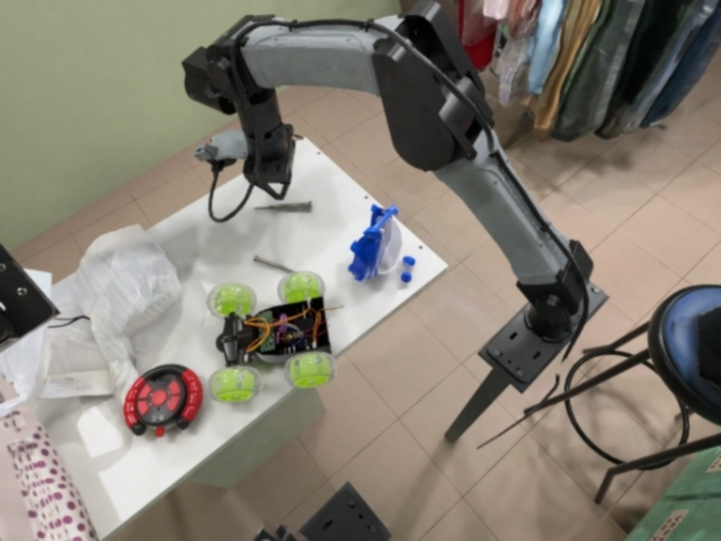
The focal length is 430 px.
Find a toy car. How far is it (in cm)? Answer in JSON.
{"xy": [317, 363], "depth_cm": 55.1}
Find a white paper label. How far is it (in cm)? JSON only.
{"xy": [101, 385], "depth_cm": 60.7}
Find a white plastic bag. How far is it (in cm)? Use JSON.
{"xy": [119, 281], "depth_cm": 59.3}
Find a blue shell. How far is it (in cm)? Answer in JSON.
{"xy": [378, 253], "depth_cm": 61.4}
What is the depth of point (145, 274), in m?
0.611
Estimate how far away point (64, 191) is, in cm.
194.7
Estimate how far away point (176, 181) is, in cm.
212.2
